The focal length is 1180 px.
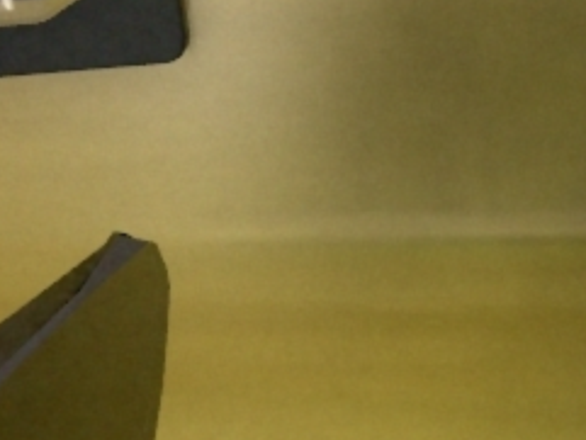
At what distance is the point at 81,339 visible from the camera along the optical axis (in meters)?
0.12

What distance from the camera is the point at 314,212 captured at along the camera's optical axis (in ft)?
0.88

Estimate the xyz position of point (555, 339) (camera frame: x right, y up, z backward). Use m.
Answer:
(0.061, -0.028, -0.274)

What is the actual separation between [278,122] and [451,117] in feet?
0.12

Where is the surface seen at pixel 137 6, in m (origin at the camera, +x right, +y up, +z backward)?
(-0.032, 0.045, -0.248)

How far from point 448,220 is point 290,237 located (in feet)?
0.12

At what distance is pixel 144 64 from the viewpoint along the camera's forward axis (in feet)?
0.83

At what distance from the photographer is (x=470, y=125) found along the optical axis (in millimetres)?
257

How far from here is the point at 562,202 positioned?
26.1 cm

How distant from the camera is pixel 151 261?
151 millimetres

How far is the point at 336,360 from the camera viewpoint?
28.2 cm

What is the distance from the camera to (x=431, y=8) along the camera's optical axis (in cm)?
24.8

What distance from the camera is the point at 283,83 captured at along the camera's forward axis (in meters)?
0.26

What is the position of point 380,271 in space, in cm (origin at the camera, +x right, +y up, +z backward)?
(2.0, -1.2, -27.2)

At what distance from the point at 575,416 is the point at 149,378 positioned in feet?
0.53
